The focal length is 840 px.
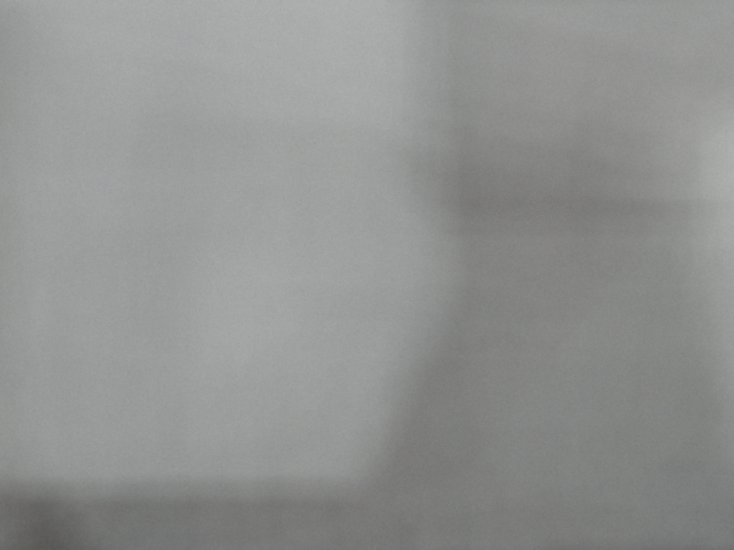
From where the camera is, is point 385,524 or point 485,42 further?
point 385,524

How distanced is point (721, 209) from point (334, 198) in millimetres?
37

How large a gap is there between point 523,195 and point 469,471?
0.032 m

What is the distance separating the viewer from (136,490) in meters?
0.092

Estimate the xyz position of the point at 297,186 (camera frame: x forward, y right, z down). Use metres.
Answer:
(0.078, -0.006, -0.008)

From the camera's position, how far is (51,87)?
74 millimetres

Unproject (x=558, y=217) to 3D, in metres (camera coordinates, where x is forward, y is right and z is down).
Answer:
(0.080, 0.018, -0.005)

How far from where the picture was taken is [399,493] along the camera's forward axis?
9.3 cm

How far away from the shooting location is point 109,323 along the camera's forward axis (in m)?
0.084

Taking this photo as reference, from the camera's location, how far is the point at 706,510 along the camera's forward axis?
9.5 centimetres

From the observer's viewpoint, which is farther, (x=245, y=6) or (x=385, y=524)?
(x=385, y=524)

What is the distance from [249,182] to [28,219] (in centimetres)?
2.1

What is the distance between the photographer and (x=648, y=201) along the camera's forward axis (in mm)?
79

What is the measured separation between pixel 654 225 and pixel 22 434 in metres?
0.068

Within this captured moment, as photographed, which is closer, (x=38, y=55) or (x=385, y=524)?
(x=38, y=55)

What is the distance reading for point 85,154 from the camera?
0.077 metres

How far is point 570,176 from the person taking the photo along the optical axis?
78mm

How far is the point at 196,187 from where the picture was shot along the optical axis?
0.256 ft

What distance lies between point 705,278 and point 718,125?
15 millimetres

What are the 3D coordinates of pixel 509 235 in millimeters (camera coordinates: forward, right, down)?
(81, 14, -4)

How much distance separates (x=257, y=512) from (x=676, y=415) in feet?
0.153
